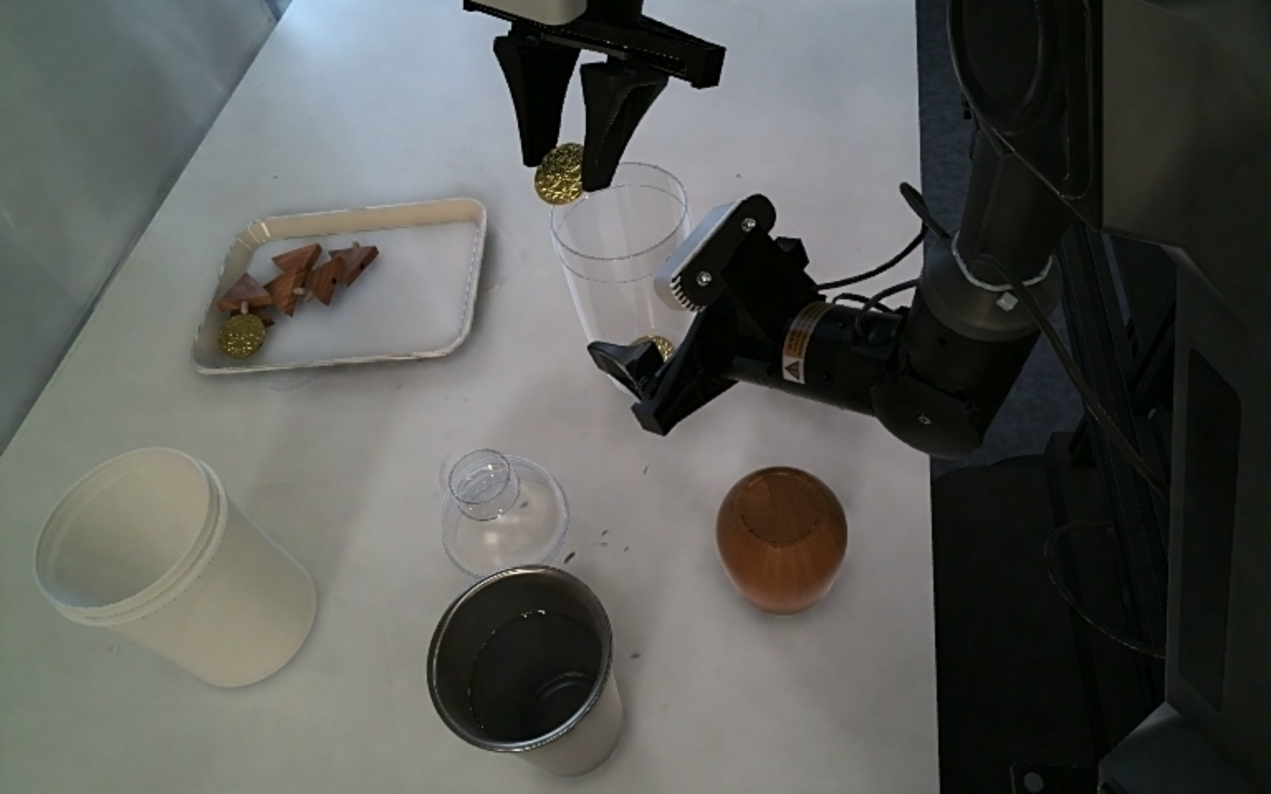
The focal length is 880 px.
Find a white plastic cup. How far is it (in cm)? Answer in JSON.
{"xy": [144, 543], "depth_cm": 54.6}
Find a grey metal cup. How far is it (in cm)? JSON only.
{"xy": [522, 640], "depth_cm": 46.5}
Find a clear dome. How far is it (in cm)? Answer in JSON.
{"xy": [474, 538], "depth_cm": 54.6}
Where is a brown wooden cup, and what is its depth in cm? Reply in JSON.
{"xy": [788, 526], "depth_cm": 48.4}
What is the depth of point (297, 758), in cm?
53.2
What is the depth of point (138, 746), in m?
0.551
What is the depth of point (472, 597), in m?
0.441
